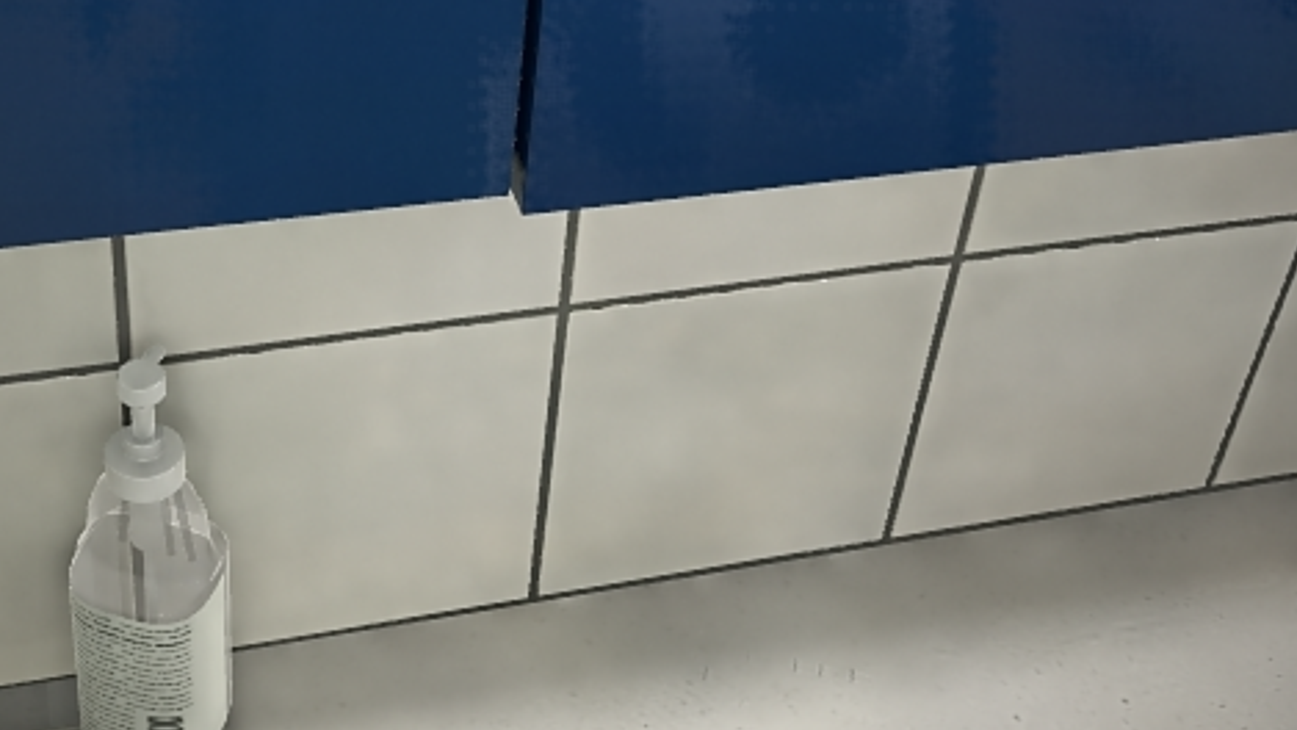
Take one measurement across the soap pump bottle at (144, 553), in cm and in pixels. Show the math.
Physical span ≈ 6.9 cm
Edges: (74, 555), (229, 551)
Apparent span = √((229 − 74)² + (555 − 551)²) = 155 px
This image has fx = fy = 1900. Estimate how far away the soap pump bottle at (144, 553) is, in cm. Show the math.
Distance from the camera = focal length × physical span / apparent span = 1900 × 6.9 / 155 = 84.6 cm
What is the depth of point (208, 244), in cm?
81.3
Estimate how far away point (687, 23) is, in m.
0.336
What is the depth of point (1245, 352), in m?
1.029
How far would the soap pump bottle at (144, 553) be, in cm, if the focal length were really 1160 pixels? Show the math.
Distance from the camera = focal length × physical span / apparent span = 1160 × 6.9 / 155 = 51.6 cm
